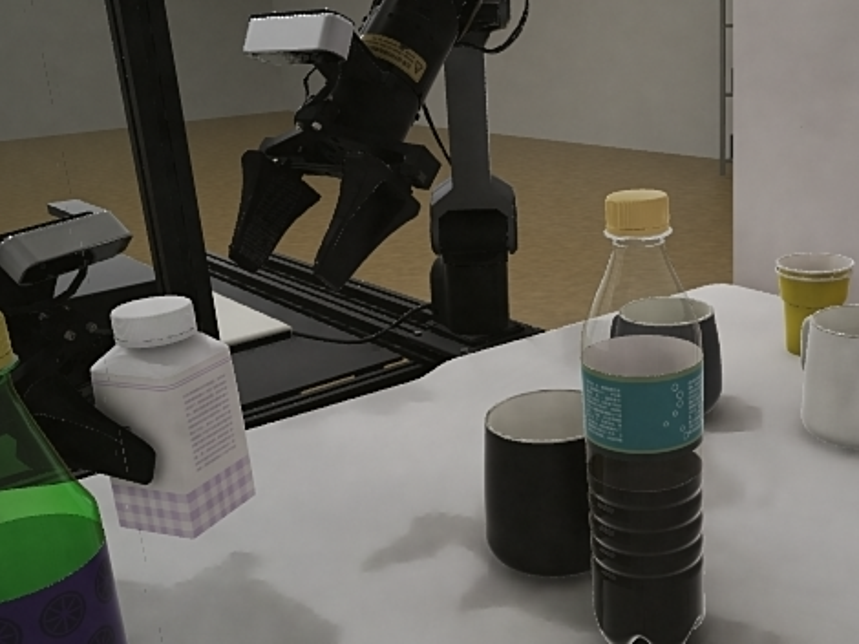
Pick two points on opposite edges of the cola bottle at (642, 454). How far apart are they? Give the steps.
Physical size ~ 20.9 cm
Endpoints: (641, 236), (644, 638)
Size in the image = sqrt((644 - 641)**2 + (638 - 236)**2) = 402 px
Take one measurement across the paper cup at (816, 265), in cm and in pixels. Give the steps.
Physical size ~ 7.4 cm
Endpoints: (774, 265), (854, 265)
Size in the image = 854 - 774 = 80 px
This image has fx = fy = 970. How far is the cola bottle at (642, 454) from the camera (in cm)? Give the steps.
Depth = focal length * physical size / size in the image = 970 * 20.9 / 402 = 50.4 cm
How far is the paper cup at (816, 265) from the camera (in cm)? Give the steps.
Depth = focal length * physical size / size in the image = 970 * 7.4 / 80 = 89.7 cm
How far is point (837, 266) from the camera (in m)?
0.944
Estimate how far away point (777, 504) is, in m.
0.664
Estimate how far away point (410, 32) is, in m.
0.618
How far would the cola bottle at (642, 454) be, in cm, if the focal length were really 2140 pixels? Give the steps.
Depth = focal length * physical size / size in the image = 2140 * 20.9 / 402 = 111.3 cm
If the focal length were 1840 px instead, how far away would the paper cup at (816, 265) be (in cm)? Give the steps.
Depth = focal length * physical size / size in the image = 1840 * 7.4 / 80 = 170.2 cm
